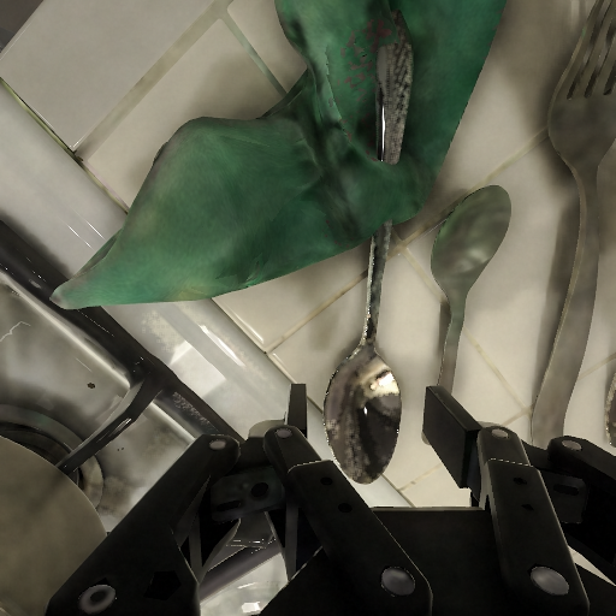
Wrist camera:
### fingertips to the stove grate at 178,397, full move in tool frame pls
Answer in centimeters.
left 8.8 cm, down 1.3 cm, forward 3.6 cm

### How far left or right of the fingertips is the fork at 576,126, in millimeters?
right 82 mm

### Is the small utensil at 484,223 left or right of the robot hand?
right

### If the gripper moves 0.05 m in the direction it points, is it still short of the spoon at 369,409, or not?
no

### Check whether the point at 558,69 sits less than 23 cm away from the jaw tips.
yes

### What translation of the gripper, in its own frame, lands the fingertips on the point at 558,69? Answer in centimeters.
right 7.2 cm, up 13.1 cm, forward 1.0 cm

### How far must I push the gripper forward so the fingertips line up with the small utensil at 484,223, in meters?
0.008 m

